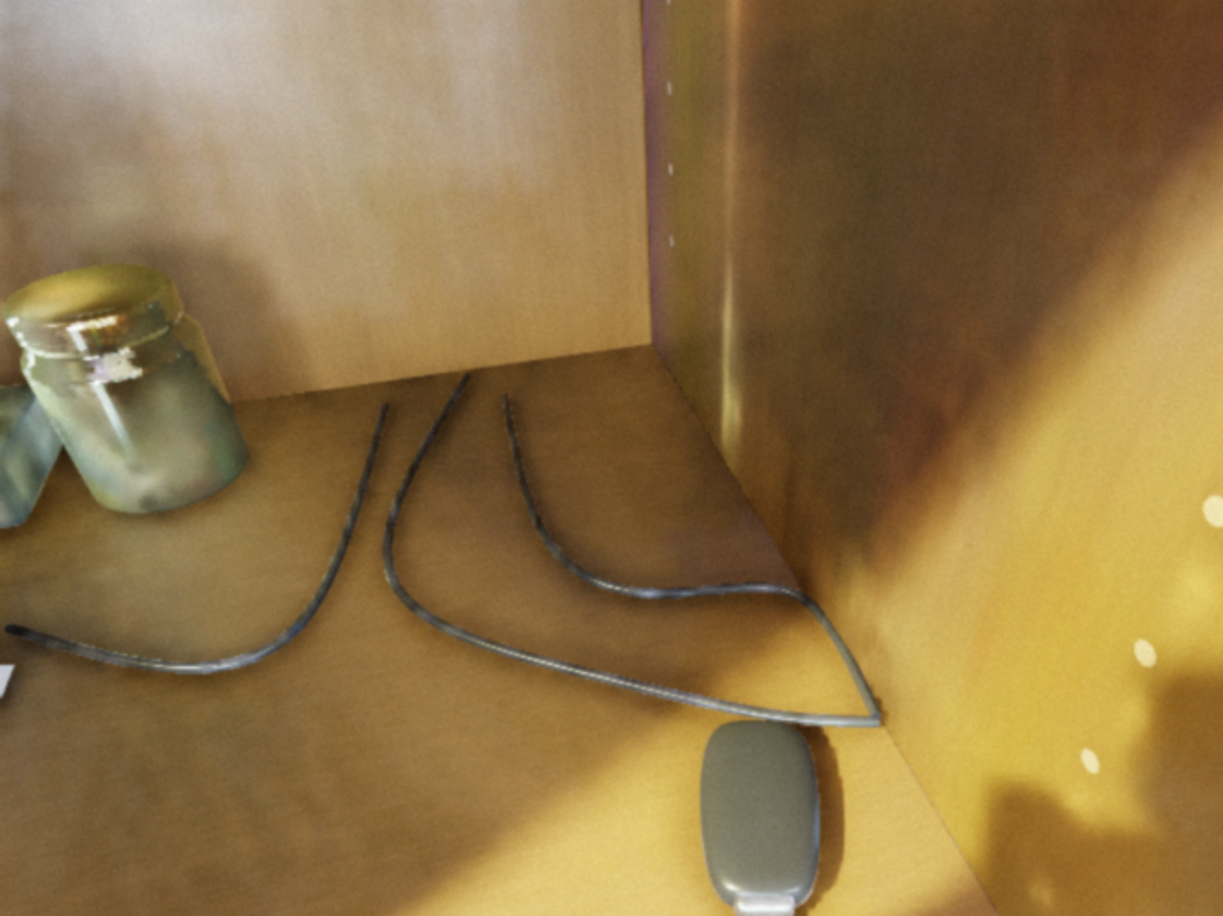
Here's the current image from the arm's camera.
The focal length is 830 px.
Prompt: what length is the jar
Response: Approximately 96 mm.

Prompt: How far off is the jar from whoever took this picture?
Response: Approximately 294 mm.

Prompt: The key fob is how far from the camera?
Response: Approximately 222 mm.

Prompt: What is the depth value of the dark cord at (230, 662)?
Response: Approximately 270 mm.

